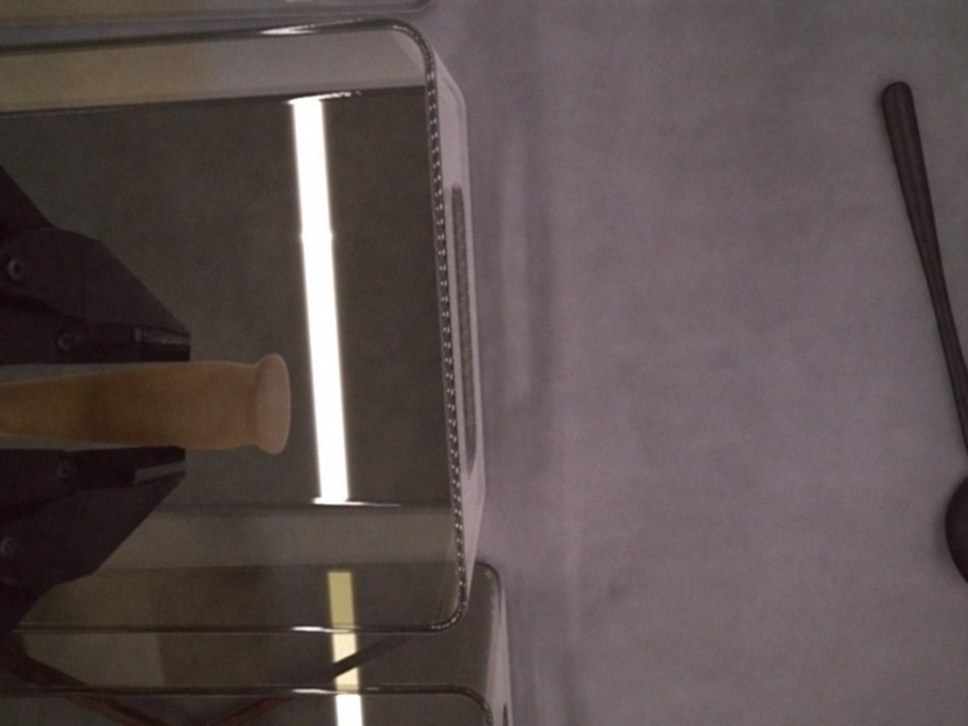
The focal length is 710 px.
- the dark spoon at [914, 186] left-right offset relative to the gripper (inches; count left as positive): -8
- required vertical end effector shift to the dark spoon at [914, 186], wrist frame (inches; positive means down): -3
- TCP to the dark spoon at [914, 186] along tool axis (inches): 3
